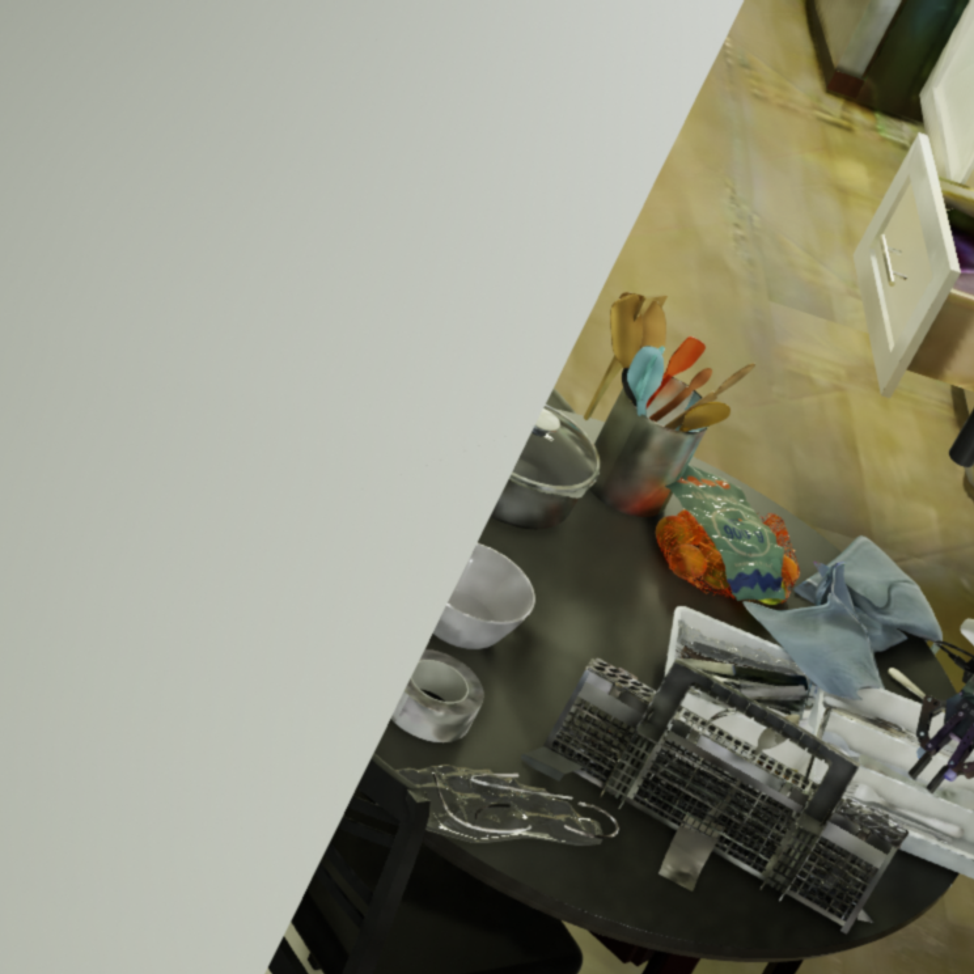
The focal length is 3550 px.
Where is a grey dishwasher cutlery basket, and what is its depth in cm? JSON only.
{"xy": [799, 846], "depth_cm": 445.1}
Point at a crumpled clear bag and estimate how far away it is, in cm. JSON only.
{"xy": [449, 793], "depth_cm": 431.5}
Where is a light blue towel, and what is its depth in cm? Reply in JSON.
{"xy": [854, 609], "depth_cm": 499.4}
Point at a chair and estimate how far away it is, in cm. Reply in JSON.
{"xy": [432, 969], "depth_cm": 453.7}
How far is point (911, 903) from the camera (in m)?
4.600
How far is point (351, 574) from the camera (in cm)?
324.8
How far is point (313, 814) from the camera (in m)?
3.430
